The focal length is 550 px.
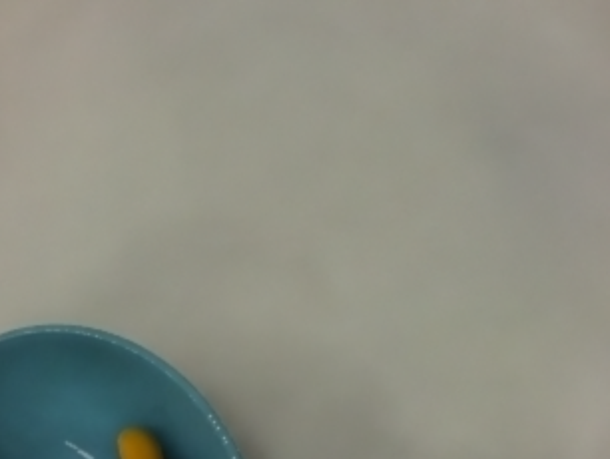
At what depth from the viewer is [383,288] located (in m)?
0.257

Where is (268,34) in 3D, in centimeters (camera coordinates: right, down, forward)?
(-2.1, -12.6, 34.2)

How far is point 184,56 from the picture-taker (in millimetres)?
339

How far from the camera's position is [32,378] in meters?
0.182

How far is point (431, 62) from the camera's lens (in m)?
0.323

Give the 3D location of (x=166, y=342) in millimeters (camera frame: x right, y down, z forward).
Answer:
(-65, 53, 250)

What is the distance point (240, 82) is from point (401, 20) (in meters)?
0.114

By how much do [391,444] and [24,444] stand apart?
157mm

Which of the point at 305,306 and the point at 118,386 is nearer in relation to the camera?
the point at 118,386

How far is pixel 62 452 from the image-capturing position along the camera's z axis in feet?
0.656

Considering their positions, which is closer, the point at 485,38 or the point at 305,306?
the point at 305,306

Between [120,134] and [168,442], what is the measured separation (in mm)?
191

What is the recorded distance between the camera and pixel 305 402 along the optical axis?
23.4 centimetres

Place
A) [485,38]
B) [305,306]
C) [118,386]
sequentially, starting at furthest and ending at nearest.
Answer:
[485,38] > [305,306] > [118,386]

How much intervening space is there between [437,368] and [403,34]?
0.210 meters

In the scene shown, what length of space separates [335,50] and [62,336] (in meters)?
0.242

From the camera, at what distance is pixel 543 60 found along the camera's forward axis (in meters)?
0.323

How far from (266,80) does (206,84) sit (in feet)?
0.119

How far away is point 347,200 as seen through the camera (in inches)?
11.04

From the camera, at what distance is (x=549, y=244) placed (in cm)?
26.4

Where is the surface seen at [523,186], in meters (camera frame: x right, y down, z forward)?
(0.116, -0.026, 0.280)

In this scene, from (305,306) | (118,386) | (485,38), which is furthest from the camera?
(485,38)
